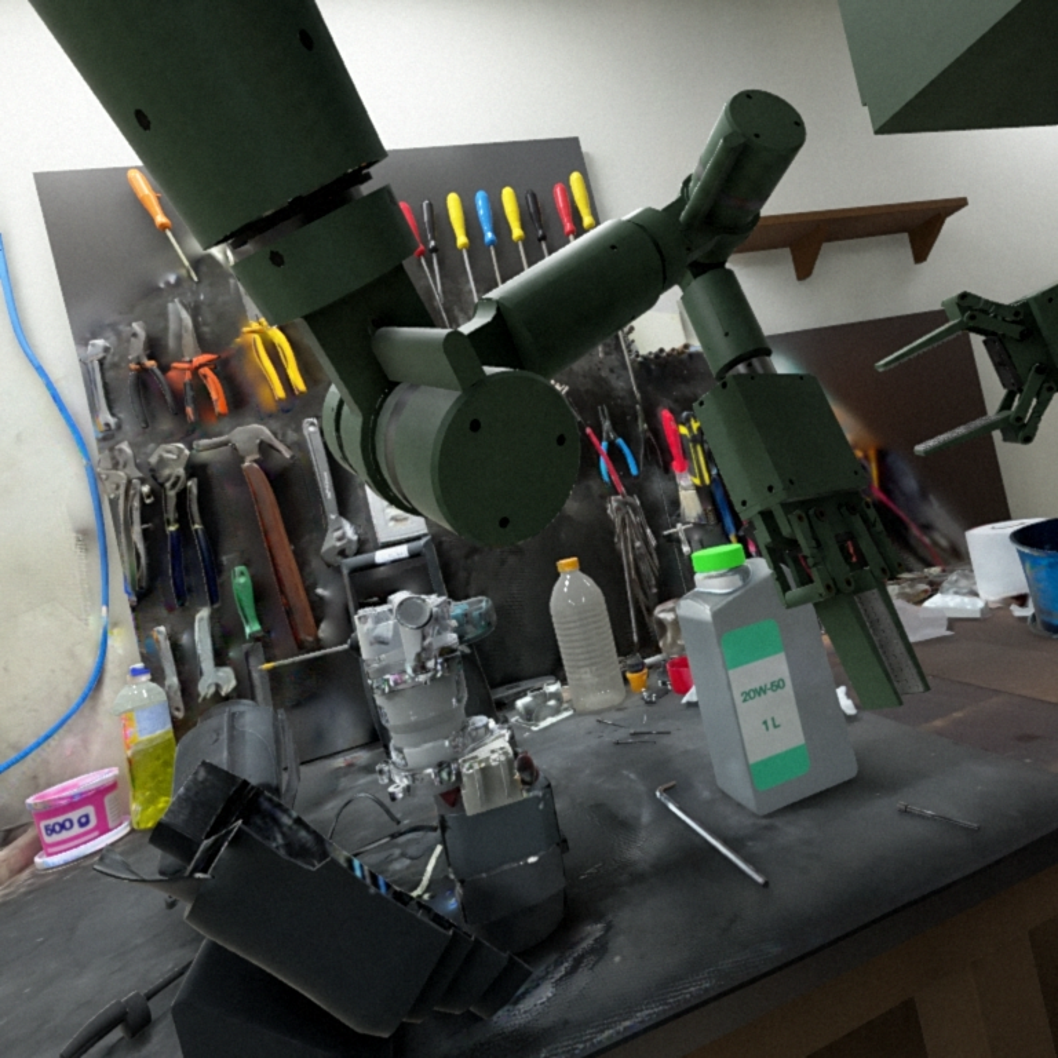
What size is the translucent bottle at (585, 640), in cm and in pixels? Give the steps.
Physical span ~ 19.9 cm
Edge pixels: (569, 570), (601, 710)
Span in the image = sqrt((601 - 569)**2 + (710 - 570)**2) = 144 px
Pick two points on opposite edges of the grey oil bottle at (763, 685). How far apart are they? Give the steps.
Physical span ~ 19.9 cm
Edge pixels: (732, 567), (794, 801)
Span in the image = sqrt((794 - 732)**2 + (801 - 567)**2) = 242 px
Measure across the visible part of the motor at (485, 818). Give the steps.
Physical span ~ 20.4 cm
Edge pixels: (402, 672), (550, 933)
Span in the image = sqrt((550 - 402)**2 + (933 - 672)**2) = 300 px
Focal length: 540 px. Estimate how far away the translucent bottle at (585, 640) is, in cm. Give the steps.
Depth = focal length * physical span / span in the image = 540 * 19.9 / 144 = 74.6 cm
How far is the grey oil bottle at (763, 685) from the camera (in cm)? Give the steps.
Depth = focal length * physical span / span in the image = 540 * 19.9 / 242 = 44.4 cm
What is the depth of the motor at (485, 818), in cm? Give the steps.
Depth = focal length * physical span / span in the image = 540 * 20.4 / 300 = 36.7 cm
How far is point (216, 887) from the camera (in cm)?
26.5
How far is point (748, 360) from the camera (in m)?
0.397
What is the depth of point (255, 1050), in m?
0.273
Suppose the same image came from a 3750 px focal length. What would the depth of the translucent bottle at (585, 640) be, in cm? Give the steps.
Depth = focal length * physical span / span in the image = 3750 * 19.9 / 144 = 518.2 cm
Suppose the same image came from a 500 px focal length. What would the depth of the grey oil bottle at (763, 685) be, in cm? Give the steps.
Depth = focal length * physical span / span in the image = 500 * 19.9 / 242 = 41.1 cm
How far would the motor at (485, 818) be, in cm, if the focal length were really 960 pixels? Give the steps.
Depth = focal length * physical span / span in the image = 960 * 20.4 / 300 = 65.3 cm
